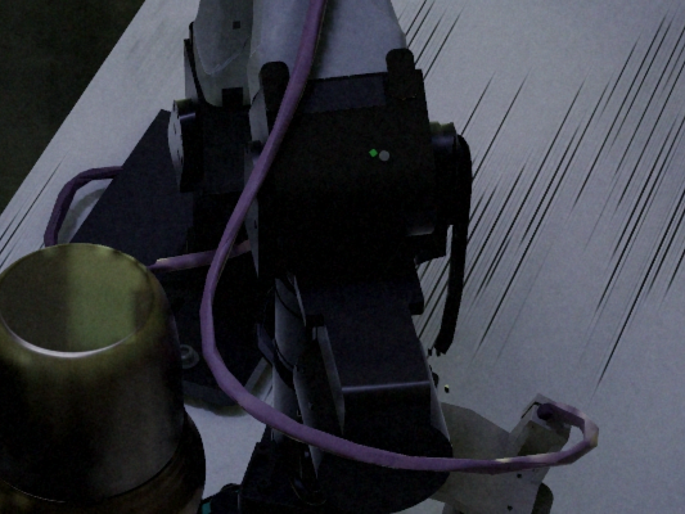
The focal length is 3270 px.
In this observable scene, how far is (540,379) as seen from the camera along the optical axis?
165.6 cm

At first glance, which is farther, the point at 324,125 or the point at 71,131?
the point at 71,131

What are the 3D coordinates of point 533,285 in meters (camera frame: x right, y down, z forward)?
(0.100, 0.015, 1.705)

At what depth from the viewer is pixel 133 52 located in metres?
1.835

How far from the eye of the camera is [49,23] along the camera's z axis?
259.3 cm

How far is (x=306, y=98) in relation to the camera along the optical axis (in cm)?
132.0

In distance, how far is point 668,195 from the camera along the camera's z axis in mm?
1757

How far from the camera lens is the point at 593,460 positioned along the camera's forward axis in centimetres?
161.6

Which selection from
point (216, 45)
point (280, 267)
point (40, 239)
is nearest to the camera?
point (280, 267)

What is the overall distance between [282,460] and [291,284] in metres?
0.104

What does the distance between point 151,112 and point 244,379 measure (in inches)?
8.96

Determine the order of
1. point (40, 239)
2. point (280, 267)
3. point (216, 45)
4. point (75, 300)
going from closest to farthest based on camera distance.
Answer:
point (75, 300) → point (280, 267) → point (216, 45) → point (40, 239)

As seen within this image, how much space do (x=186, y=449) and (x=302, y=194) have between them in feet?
0.368

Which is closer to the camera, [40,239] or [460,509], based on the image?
[460,509]

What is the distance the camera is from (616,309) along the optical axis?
169.4cm

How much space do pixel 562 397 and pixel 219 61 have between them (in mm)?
255

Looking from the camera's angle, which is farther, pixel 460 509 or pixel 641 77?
pixel 641 77

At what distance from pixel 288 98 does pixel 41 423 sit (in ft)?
0.551

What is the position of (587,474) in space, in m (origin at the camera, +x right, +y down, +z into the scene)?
(0.121, 0.107, 1.609)

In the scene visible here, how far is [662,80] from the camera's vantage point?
1.826 m

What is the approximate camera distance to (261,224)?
1333mm

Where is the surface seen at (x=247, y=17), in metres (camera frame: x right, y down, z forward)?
(-0.045, -0.112, 1.534)

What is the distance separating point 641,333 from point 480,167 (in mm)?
148
